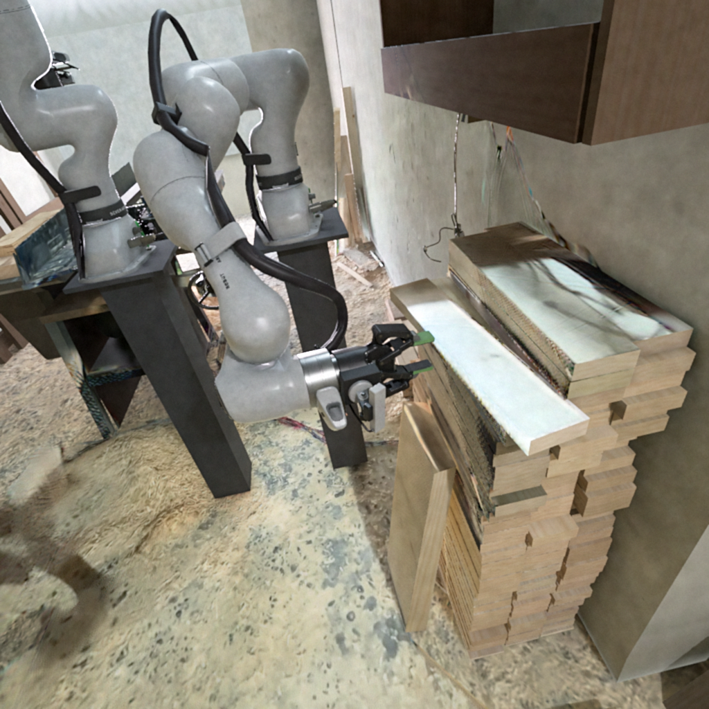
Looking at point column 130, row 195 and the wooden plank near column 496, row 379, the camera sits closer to the wooden plank near column 496, row 379.
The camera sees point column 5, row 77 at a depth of 33 inches.
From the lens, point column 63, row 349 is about 66 inches away.
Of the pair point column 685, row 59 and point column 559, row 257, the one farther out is point column 559, row 257.
